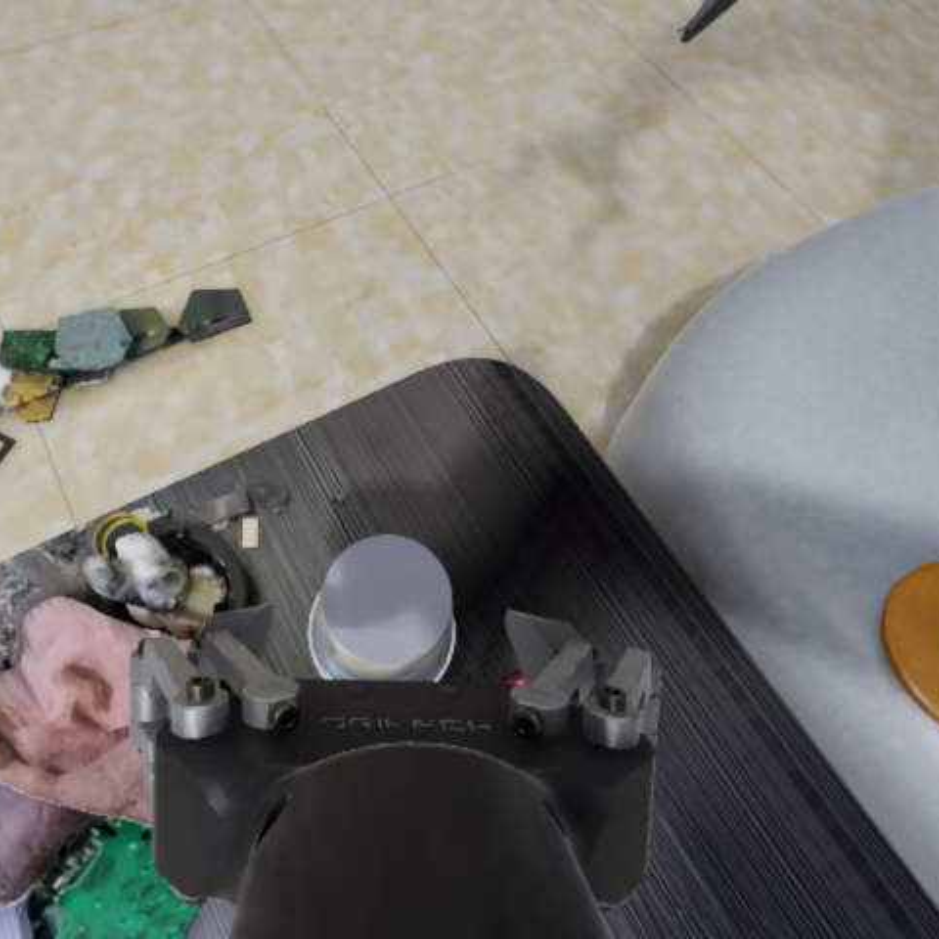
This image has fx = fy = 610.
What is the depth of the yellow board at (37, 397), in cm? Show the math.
True span ≈ 6.2 cm
Endpoints: (2, 394), (58, 400)
Apparent span = √((58 - 2)² + (400 - 394)²) = 56 px
Distance from the camera = focal length × true span / apparent span = 610 × 6.2 / 56 = 67.5 cm
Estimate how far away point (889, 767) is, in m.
0.33
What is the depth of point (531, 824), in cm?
7.7
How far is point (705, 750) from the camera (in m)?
0.31
